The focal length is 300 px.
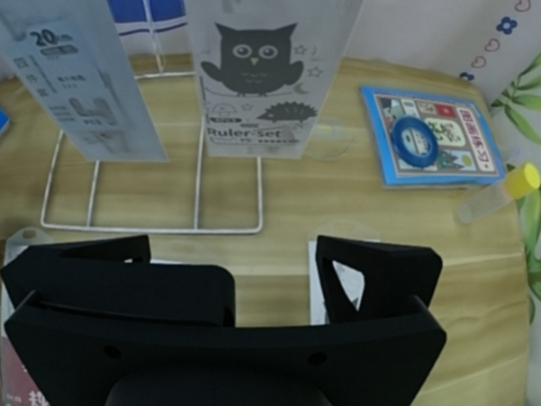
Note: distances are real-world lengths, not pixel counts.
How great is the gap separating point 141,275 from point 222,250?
8.73 inches

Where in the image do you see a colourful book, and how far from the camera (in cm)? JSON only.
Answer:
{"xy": [455, 160], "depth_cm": 34.4}

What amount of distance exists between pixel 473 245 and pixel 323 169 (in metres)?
0.21

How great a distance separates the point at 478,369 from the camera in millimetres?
268

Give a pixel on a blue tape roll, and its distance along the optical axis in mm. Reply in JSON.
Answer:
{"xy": [395, 139], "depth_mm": 333}

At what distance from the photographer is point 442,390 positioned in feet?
0.85

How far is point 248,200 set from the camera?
307 mm

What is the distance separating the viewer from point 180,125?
0.33 meters

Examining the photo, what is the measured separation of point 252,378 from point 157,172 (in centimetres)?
29.2

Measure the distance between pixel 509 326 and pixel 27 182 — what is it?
0.65 m

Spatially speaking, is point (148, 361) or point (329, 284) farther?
point (329, 284)

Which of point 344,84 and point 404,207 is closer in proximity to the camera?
point 404,207

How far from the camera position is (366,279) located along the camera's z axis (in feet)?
0.32

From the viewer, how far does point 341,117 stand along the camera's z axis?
351 millimetres

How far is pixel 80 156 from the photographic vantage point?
1.000ft

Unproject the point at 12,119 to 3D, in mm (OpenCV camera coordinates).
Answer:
(-375, -126, 313)

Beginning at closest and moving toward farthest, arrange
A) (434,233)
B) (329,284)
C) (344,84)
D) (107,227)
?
(329,284)
(107,227)
(434,233)
(344,84)

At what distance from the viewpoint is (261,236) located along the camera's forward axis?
0.30 meters

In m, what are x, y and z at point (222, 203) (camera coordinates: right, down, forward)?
(-0.049, 0.000, 0.303)
